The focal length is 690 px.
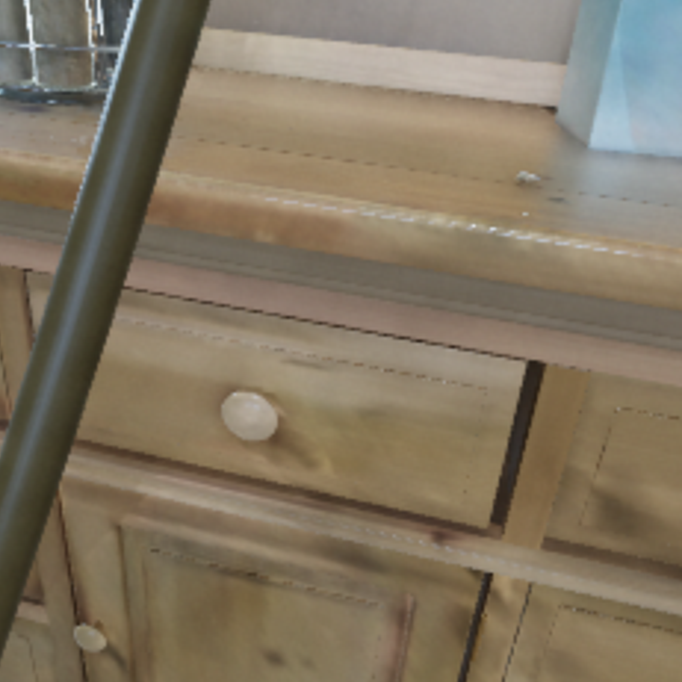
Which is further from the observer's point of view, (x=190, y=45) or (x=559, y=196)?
(x=559, y=196)

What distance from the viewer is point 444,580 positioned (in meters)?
0.578

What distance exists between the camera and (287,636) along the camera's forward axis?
2.166 ft

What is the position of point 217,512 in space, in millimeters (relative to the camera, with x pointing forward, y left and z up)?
(603, 107, -148)

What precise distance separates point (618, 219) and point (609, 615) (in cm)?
33.4

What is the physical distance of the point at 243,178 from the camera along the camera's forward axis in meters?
0.410

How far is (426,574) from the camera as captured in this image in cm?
57.9

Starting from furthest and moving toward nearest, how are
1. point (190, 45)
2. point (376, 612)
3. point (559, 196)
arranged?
point (376, 612) → point (559, 196) → point (190, 45)

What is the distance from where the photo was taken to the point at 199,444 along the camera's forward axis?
0.565m

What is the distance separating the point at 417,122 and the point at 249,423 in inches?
11.86

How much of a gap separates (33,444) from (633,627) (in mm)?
607

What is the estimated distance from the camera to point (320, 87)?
2.379 ft

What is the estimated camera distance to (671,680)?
0.565 m

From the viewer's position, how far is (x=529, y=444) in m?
0.500

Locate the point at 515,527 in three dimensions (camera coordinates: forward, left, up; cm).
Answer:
(53.8, -13.7, -14.5)

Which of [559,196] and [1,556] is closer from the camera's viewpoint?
[1,556]

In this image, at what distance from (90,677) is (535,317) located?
0.642m

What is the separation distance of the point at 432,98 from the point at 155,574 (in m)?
0.553

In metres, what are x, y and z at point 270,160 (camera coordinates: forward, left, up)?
(0.449, 0.046, 0.119)

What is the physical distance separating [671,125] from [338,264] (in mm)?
310

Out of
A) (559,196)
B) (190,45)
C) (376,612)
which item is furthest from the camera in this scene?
(376,612)

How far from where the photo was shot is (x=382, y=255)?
0.398 m
